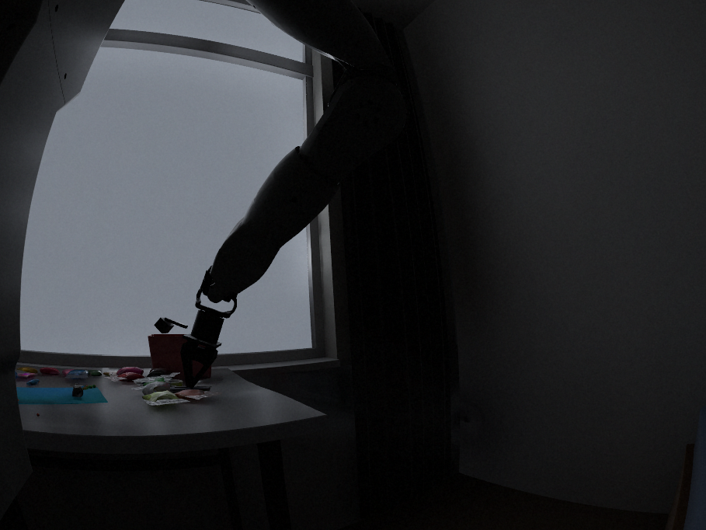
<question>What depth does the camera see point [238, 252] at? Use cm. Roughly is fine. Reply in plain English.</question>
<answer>It's roughly 53 centimetres from the lens.</answer>
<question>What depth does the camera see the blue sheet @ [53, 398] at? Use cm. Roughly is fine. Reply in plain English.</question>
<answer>Around 35 centimetres.</answer>
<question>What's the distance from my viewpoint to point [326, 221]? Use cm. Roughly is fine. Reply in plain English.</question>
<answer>127 centimetres from the camera.</answer>
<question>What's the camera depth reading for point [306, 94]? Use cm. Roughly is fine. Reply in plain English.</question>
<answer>Depth: 146 centimetres.</answer>
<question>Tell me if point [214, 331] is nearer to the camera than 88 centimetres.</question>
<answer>Yes</answer>
